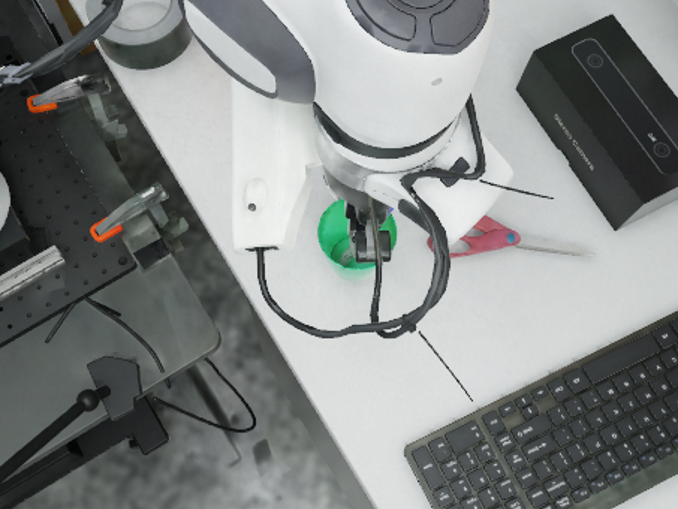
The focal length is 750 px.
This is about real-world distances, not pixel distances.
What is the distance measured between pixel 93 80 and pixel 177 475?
35.80 inches

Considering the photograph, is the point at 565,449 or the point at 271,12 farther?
the point at 565,449

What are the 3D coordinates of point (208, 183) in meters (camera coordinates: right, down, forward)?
(-0.145, -0.079, 0.835)

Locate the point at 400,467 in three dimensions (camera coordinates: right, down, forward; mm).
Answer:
(60, 209, 740)

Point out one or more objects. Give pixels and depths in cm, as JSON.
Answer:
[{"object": "red scissors", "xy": [493, 234], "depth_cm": 81.7}]

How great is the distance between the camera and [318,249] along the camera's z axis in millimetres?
814

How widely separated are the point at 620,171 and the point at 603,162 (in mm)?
24

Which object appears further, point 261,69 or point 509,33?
point 509,33

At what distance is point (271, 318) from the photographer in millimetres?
786

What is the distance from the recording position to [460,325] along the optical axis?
79.1cm

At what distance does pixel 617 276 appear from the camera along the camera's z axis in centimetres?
81.6

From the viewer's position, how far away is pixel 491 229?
0.819 metres

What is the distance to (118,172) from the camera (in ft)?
3.149

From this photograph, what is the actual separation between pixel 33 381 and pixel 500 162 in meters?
0.637

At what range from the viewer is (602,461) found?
0.730 meters

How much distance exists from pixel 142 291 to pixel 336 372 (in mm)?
284

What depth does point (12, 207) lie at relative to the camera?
0.927 m
